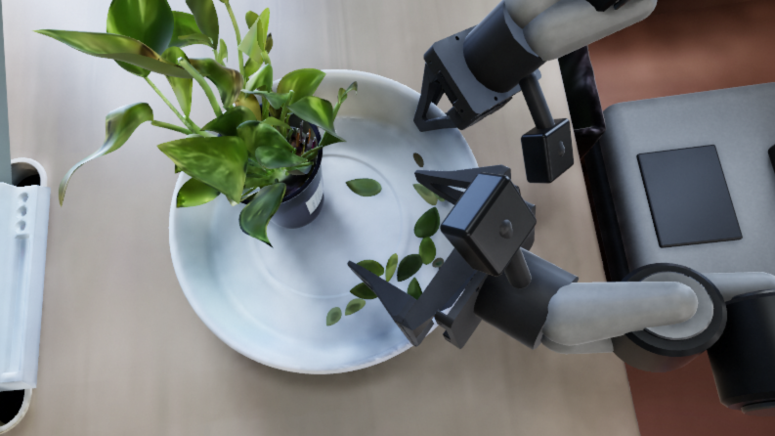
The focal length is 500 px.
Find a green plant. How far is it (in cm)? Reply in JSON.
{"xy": [252, 155], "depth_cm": 39.8}
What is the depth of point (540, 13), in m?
0.355
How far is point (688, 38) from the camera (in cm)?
128.1
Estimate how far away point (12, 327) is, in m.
0.506
